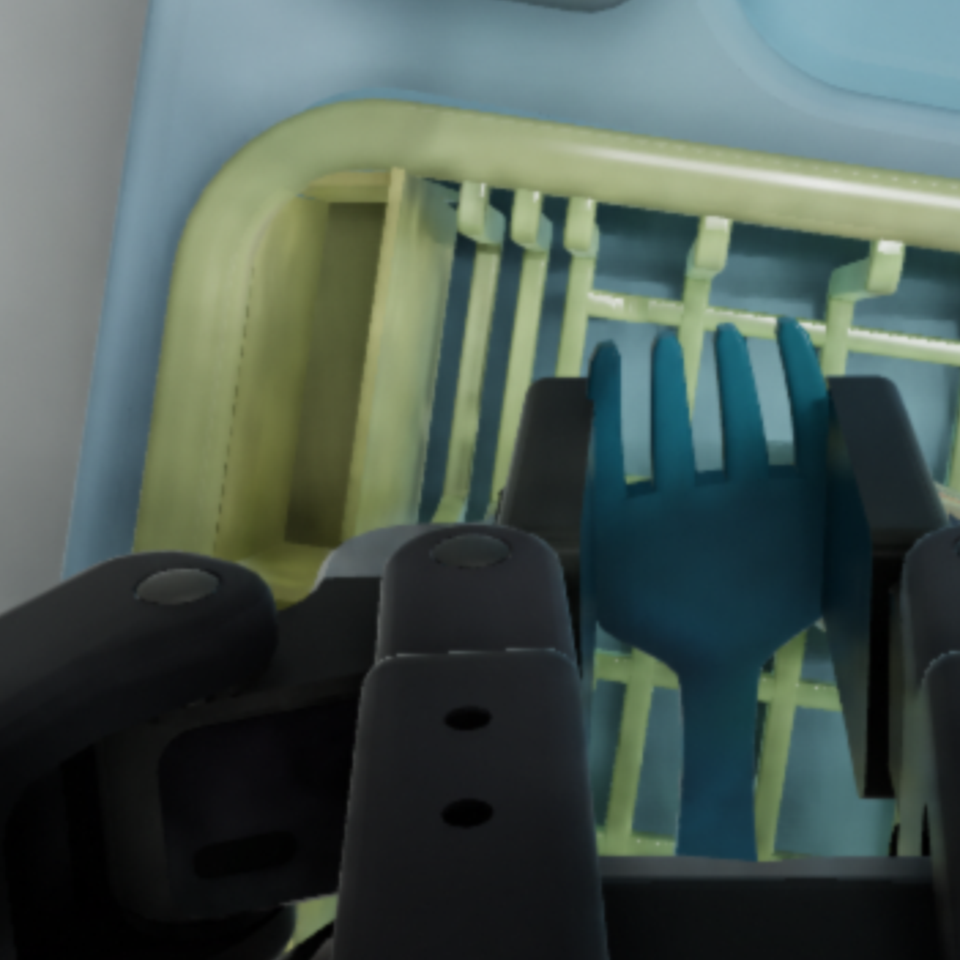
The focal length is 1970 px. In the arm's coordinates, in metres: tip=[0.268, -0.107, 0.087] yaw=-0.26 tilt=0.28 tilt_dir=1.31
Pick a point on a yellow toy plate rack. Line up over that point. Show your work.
Yellow toy plate rack: pixel (318, 428)
Spot straight below the gripper: (681, 389)
Offset right in the picture ~ -0.060 m
Offset up in the picture ~ -0.006 m
Picture right, in the arm's axes = (cos(yaw), sin(yaw)) = (cos(-0.26), sin(-0.26)) = (0.966, -0.257)
Picture up, in the arm's axes = (-sin(yaw), cos(yaw)) = (0.257, 0.966)
Move = offset right * picture right + offset up * picture up = -0.060 * (0.966, -0.257) + (-0.006) * (0.257, 0.966) = (-0.060, 0.010) m
Target = tip + move = (0.268, -0.107) + (-0.060, 0.010) = (0.208, -0.097) m
Distance to move = sqrt((-0.060)**2 + 0.010**2) = 0.061 m
Lined up before the move (within 0.02 m)? 0.061 >= 0.02, so no
